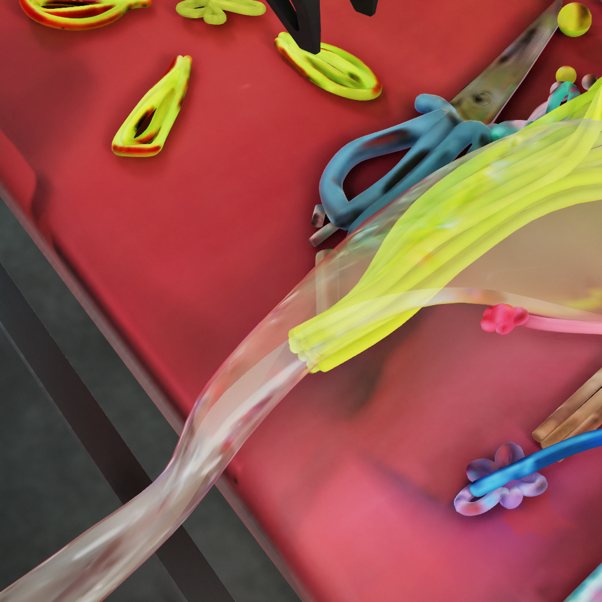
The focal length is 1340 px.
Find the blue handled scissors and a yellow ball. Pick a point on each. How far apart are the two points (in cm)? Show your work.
Blue handled scissors: at (431, 148), depth ≈ 68.4 cm
Yellow ball: at (575, 26), depth ≈ 72.9 cm
Gap across the image ≈ 10.9 cm
Depth gap = 72.9 − 68.4 = 4.5 cm
Total distance = √(gap across the image² + depth gap²) = √(10.9² + 4.5²) = 11.8 cm
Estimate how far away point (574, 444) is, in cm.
55.8
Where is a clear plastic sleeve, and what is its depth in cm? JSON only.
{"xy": [437, 252], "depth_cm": 57.3}
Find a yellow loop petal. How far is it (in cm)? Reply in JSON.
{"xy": [158, 96], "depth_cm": 72.2}
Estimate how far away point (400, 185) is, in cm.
66.5
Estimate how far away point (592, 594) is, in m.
0.527
